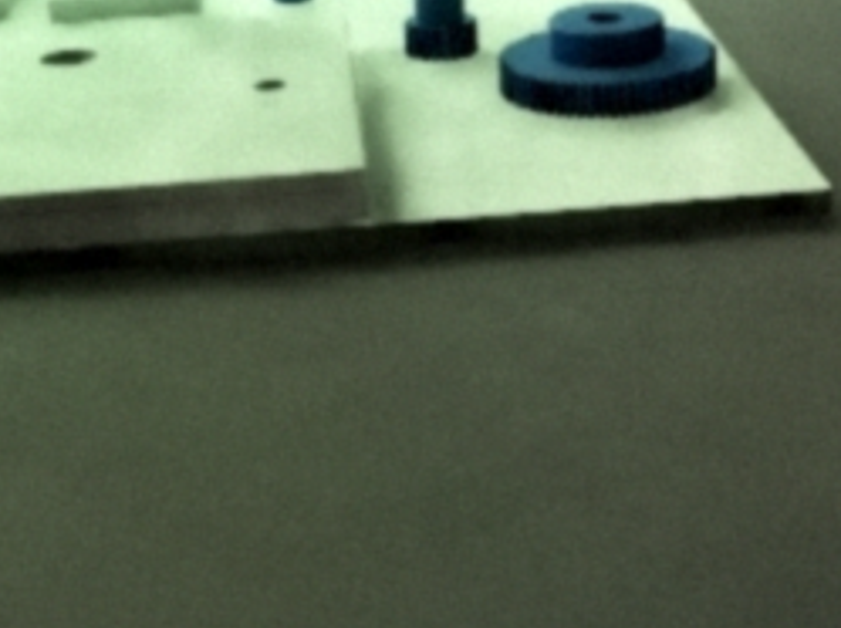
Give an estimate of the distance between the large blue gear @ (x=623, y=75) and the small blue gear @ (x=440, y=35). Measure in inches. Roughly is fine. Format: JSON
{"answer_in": 3}
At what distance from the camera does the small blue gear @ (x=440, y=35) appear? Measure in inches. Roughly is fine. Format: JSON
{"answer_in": 24}
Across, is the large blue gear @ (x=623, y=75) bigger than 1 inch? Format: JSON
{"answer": true}
